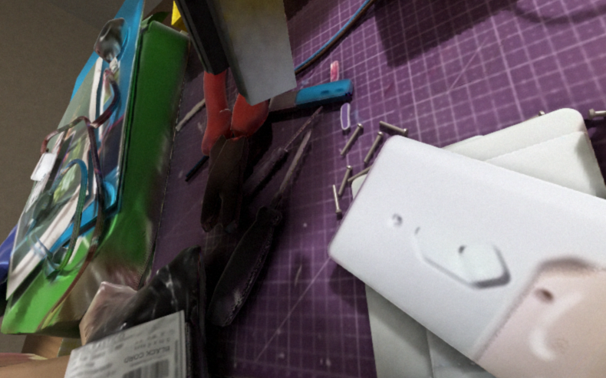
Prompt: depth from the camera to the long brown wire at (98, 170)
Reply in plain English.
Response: Estimated at 28.8 centimetres.

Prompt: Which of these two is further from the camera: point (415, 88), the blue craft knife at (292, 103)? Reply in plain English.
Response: It would be the blue craft knife at (292, 103).

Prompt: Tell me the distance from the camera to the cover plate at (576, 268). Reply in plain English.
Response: 8.4 centimetres.

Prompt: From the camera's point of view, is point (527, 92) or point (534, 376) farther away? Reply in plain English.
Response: Point (527, 92) is more distant.

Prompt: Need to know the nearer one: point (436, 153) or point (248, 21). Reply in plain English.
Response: Point (248, 21) is in front.

